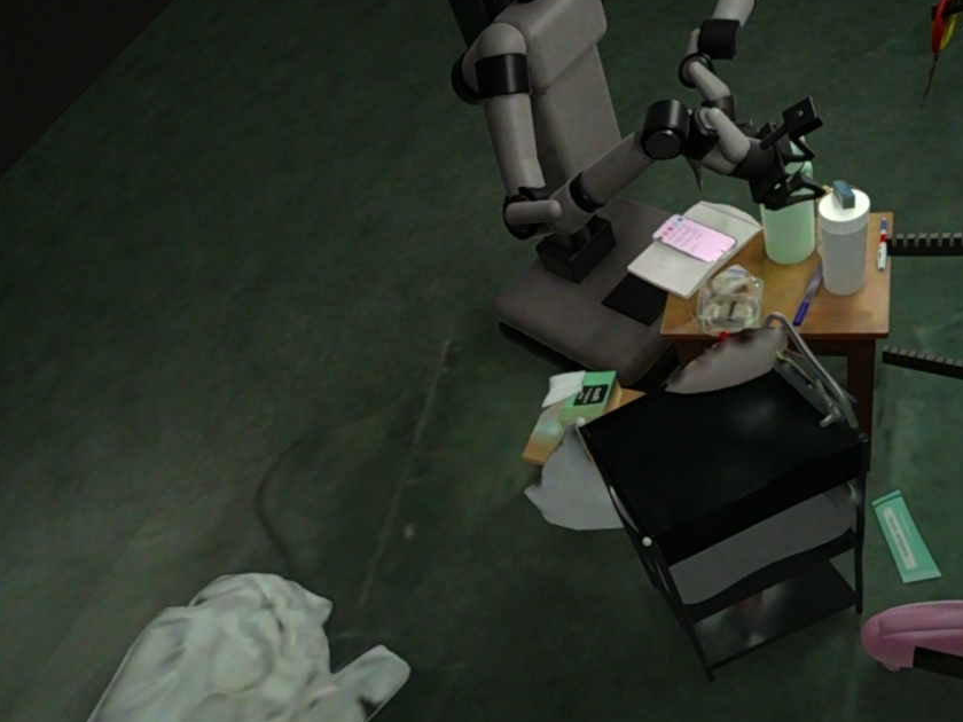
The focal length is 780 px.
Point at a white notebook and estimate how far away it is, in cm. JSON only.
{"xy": [731, 221], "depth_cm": 150.8}
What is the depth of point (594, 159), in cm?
161.4
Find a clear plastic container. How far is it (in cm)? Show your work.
Location: (733, 308)
Edges: (697, 308), (762, 305)
Size in the image = sqrt((762 - 697)**2 + (308 - 305)**2) = 65 px
Actual size ~ 11.1 cm
Depth = focal length * actual size / size in the image = 780 * 11.1 / 65 = 133.2 cm
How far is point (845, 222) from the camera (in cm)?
119.6
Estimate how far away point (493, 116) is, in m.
1.280
